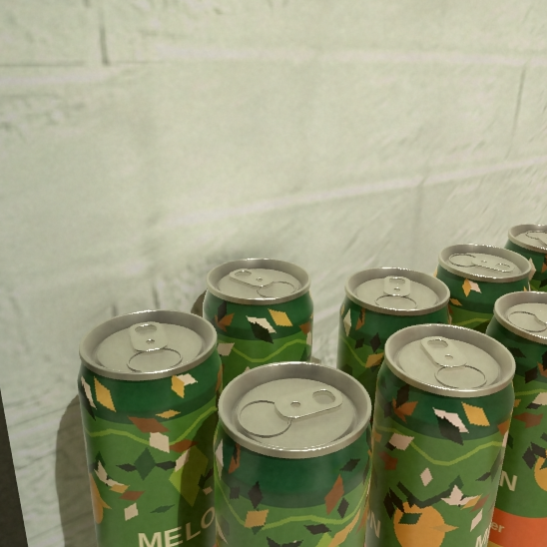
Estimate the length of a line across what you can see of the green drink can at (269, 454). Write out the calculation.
Real span ≈ 5.1 cm
Endpoints: (213, 454), (373, 454)
Apparent span = 373 - 213 = 160 px
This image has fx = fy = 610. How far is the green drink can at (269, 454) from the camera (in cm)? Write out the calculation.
Distance from the camera = focal length · real span / apparent span = 610 · 5.1 / 160 = 19.4 cm
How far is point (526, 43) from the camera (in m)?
0.439
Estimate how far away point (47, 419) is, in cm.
28.3
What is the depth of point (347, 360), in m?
0.288
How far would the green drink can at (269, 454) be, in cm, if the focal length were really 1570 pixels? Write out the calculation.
Distance from the camera = focal length · real span / apparent span = 1570 · 5.1 / 160 = 50.0 cm
